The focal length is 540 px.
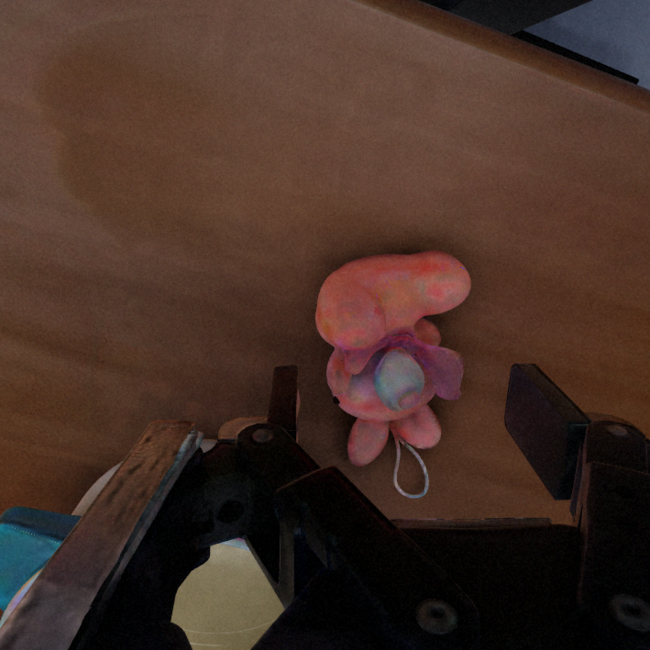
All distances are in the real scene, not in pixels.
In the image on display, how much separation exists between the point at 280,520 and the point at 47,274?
0.449 ft

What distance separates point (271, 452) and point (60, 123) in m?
0.132

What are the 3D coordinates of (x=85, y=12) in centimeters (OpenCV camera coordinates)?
(-7.1, -9.3, 16.2)

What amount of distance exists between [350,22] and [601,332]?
14.1cm

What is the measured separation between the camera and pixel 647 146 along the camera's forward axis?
18.2 centimetres

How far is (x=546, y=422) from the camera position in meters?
0.139

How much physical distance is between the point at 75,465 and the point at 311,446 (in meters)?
0.096

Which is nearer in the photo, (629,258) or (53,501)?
(629,258)

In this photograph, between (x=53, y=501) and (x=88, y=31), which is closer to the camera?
(x=88, y=31)

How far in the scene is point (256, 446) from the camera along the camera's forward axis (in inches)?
4.43

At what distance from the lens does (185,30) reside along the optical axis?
164mm

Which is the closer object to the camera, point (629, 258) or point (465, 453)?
point (629, 258)

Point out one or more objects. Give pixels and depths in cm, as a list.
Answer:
- pink plush toy [364,296]: 16.0 cm

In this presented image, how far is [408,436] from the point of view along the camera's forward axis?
20.8 centimetres

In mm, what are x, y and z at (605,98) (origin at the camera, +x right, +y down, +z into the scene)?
(90, -73, 176)

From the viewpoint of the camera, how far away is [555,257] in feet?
0.637

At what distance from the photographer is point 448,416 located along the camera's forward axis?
216mm

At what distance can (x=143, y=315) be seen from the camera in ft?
0.643
